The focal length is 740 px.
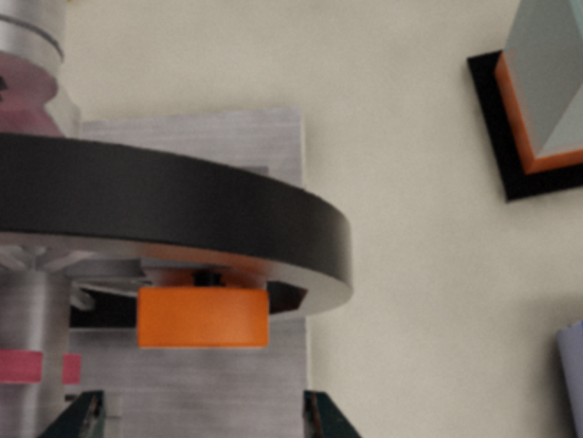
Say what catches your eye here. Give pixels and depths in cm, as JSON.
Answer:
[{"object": "orange block", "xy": [243, 316], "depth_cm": 12.5}, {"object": "clear container", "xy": [569, 46], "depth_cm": 16.4}]

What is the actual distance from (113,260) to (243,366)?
75mm

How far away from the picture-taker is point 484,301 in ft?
0.73

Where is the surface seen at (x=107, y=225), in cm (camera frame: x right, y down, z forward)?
(-2.4, 0.1, 9.4)

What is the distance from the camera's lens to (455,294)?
0.736ft

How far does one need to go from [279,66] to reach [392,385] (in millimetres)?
108

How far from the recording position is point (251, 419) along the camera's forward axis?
209 mm

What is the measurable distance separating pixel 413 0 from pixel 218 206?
16.9 cm

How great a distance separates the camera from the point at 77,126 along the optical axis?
158mm

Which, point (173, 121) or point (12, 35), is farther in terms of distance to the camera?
point (173, 121)

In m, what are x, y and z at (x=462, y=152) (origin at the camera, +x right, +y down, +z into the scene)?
(0.053, -0.021, 0.234)

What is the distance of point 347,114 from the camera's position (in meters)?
0.24

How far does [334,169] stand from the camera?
0.780 ft

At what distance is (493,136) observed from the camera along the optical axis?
230 mm

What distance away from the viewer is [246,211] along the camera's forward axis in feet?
0.35

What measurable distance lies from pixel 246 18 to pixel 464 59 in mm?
74

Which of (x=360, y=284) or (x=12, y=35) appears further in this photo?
(x=360, y=284)
